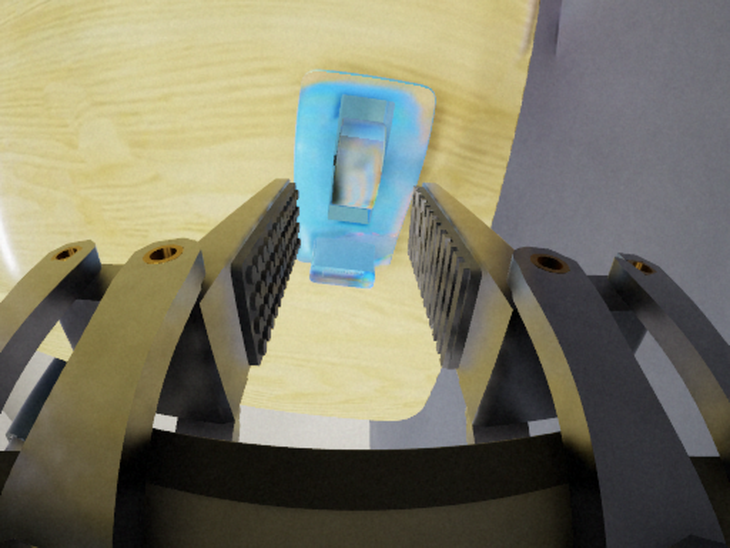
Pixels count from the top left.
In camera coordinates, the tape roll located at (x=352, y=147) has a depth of 12.5 centimetres.
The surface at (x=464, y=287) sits 5.4 centimetres from the camera.
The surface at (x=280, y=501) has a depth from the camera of 1.9 centimetres.
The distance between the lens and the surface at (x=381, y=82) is 12.0 centimetres.
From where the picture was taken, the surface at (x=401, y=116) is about 12.4 centimetres away.
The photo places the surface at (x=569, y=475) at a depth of 2.0 centimetres.
